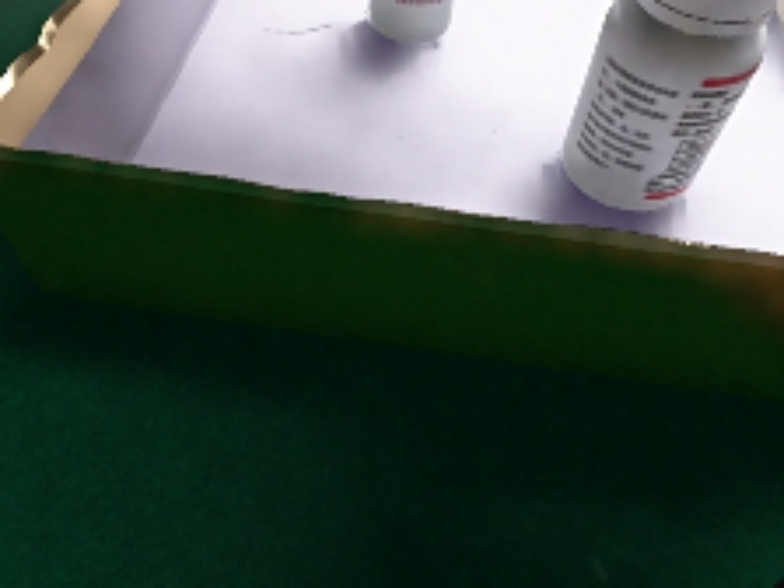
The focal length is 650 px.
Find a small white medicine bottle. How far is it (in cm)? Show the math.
Location: (649, 85)
Edge pixels: (626, 209), (685, 31)
Span in pixels = sqrt((685 - 626)^2 + (209 - 31)^2) = 188 px
Actual span: about 4.3 cm
Depth = focal length * actual span / span in pixels = 650 * 4.3 / 188 = 14.9 cm
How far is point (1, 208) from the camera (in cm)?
12.8
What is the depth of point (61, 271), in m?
0.14
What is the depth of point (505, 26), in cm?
21.6
